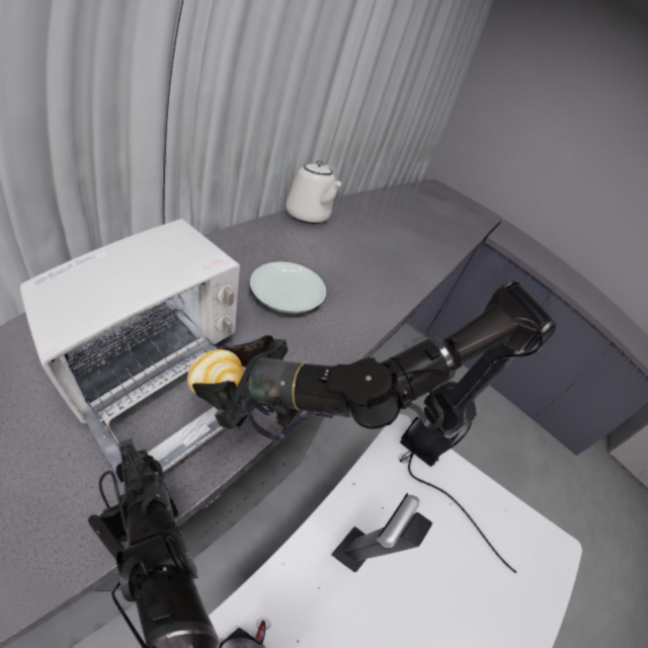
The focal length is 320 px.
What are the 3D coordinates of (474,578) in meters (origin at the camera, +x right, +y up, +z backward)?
(0.318, -0.539, -0.473)

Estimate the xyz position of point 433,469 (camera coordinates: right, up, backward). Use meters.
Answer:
(0.253, -0.335, -0.657)

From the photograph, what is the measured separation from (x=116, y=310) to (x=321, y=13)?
1.024 metres

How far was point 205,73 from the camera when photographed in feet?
1.958

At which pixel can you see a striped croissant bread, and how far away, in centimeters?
(214, 369), 39.4 centimeters

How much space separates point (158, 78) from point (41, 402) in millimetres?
709

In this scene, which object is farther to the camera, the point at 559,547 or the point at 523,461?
the point at 523,461

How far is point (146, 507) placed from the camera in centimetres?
25.7

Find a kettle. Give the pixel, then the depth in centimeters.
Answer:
(304, 207), 105.7 centimeters

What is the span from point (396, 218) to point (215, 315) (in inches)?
41.69

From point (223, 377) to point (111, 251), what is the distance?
331mm

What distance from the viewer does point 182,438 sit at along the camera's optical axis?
0.454 meters

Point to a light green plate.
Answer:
[300, 288]

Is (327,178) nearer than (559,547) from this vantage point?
No

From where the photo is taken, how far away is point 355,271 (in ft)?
3.160

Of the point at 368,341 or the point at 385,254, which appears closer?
the point at 368,341

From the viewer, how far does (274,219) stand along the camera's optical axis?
108.5 centimetres

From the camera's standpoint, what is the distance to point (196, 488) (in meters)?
0.437

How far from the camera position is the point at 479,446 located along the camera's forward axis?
5.251ft

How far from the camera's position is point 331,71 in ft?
2.723
